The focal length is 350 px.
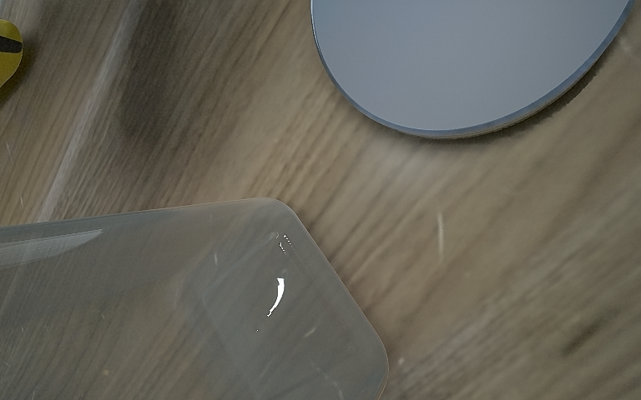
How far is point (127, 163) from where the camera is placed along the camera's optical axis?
0.586ft

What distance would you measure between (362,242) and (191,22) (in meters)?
0.120

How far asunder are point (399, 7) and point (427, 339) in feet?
0.343

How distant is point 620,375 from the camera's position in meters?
0.096

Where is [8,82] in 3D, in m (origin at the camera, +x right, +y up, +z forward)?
(-0.197, 0.075, 0.222)

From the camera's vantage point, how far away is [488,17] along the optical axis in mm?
91

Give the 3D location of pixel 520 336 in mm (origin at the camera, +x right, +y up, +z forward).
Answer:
(60, -41, 106)

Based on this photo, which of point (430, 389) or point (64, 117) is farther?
point (64, 117)

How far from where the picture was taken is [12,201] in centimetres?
23.2

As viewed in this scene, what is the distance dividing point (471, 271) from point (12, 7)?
29.3 cm

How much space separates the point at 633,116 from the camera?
0.091m

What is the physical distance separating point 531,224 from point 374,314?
5.9 centimetres

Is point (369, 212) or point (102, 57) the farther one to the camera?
point (102, 57)

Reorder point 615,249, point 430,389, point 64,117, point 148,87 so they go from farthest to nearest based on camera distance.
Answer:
point 64,117 → point 148,87 → point 430,389 → point 615,249

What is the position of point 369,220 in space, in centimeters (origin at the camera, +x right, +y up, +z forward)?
(1.7, -0.7, 12.4)

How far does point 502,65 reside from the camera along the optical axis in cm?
9.0

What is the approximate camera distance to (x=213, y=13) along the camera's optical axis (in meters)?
0.147

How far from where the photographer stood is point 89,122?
0.622 feet

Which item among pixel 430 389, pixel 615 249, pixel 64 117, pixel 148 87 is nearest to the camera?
pixel 615 249

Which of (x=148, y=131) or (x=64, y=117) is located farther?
(x=64, y=117)

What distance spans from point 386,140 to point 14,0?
0.248 m

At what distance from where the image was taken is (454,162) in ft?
0.362
